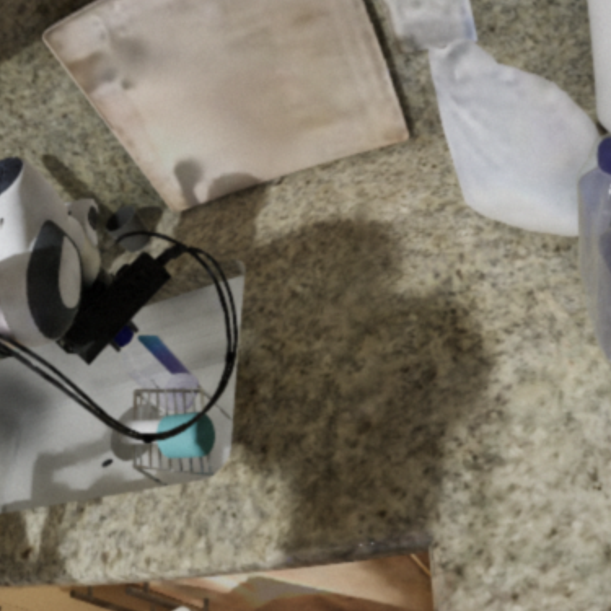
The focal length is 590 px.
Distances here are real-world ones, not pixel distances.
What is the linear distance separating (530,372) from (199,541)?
0.374 metres

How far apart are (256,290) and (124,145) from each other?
1.029 feet

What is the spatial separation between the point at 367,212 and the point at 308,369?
239mm

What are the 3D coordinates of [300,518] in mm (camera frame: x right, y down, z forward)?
(-6, 202, 540)

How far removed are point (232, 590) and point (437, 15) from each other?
32.96 inches

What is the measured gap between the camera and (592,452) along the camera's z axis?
0.470 m

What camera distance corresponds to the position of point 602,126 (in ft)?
2.371

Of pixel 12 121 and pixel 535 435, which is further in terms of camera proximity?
pixel 12 121

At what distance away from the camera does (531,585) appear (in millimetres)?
420

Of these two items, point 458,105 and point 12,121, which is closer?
point 458,105

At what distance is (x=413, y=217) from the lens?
0.733 meters

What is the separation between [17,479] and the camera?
105.1 cm

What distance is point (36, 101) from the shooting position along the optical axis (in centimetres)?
79.4

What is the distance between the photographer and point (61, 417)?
43.24 inches

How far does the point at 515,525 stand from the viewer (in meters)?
0.458

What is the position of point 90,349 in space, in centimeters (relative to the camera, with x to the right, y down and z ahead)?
(-22.7, 3.9, 60.1)
